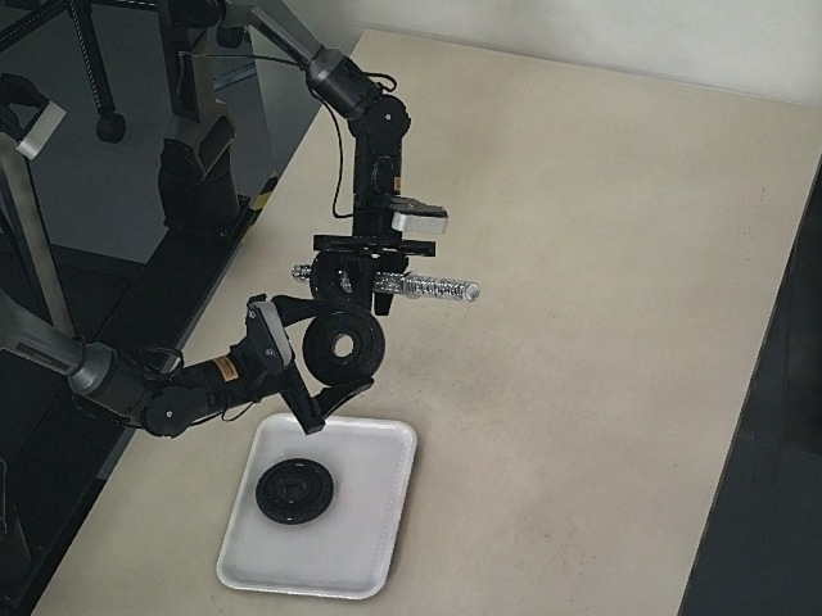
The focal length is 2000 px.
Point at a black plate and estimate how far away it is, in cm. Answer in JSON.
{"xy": [319, 363], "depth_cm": 221.7}
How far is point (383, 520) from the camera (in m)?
2.32
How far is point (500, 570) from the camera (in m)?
2.27
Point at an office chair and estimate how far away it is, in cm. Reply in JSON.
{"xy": [107, 132], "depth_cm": 393.7}
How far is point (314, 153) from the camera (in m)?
2.79
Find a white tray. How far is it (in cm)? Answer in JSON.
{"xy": [317, 549], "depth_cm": 230.0}
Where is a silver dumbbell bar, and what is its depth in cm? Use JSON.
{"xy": [416, 284], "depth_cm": 230.3}
